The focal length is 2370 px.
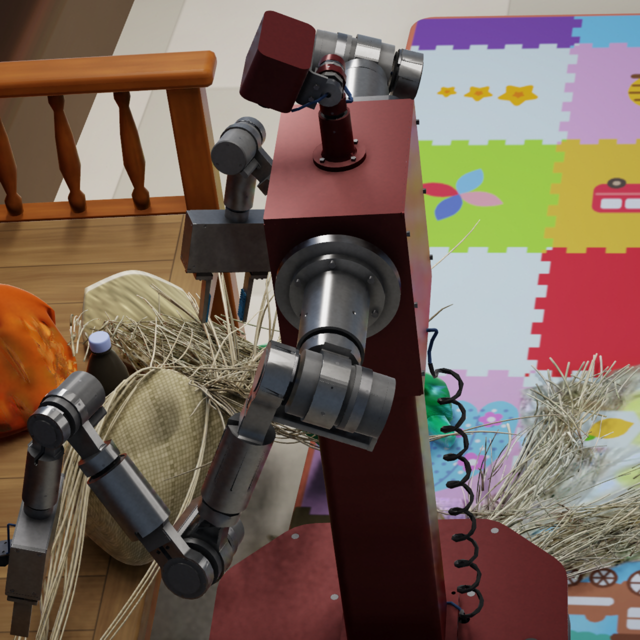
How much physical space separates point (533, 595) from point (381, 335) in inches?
28.10

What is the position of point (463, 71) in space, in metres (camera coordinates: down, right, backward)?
(-0.564, 0.327, -5.393)

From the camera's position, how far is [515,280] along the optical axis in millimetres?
4737

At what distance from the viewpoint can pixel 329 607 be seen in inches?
140.91

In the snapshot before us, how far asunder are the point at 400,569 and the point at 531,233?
164.5 centimetres

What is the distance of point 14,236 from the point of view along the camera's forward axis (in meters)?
4.300

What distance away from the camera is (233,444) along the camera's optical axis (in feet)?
9.170

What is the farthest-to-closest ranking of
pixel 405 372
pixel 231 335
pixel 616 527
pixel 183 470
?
1. pixel 616 527
2. pixel 231 335
3. pixel 183 470
4. pixel 405 372

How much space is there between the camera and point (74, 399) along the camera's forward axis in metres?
2.824

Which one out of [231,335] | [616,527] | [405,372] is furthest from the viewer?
[616,527]

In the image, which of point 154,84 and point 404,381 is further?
point 154,84

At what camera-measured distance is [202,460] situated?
3442 mm

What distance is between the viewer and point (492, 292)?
471.2 centimetres

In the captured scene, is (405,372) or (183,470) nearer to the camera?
(405,372)

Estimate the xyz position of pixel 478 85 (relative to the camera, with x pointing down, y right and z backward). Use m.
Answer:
(-0.528, 0.356, -5.340)

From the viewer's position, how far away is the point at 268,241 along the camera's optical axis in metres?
2.931

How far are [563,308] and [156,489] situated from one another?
1420mm

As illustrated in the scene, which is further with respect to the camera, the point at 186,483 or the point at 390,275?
the point at 186,483

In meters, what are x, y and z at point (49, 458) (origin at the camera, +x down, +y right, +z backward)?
(0.165, -0.322, -2.827)

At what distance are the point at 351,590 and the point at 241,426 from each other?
0.649 m

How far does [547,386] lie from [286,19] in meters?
1.666

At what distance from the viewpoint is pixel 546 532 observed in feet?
13.384

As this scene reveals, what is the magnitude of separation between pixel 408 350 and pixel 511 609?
0.671 m
